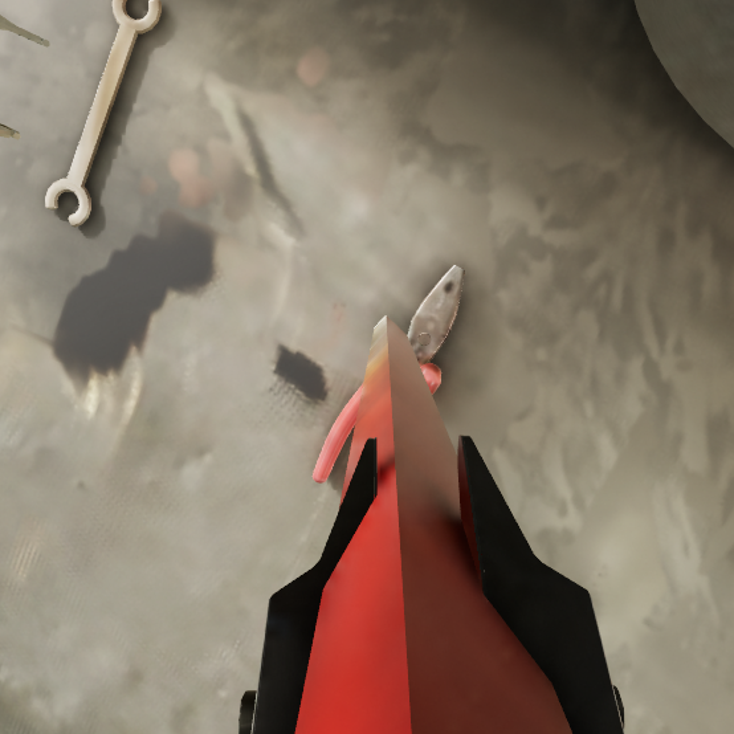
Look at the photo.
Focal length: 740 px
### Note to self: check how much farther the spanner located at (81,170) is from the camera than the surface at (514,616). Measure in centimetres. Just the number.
48.0

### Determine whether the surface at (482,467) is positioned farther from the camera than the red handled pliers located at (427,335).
no

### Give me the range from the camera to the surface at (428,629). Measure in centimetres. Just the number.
6.2

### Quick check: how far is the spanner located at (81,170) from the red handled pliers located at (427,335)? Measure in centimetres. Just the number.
29.3

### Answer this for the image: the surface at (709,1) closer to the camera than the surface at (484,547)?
no

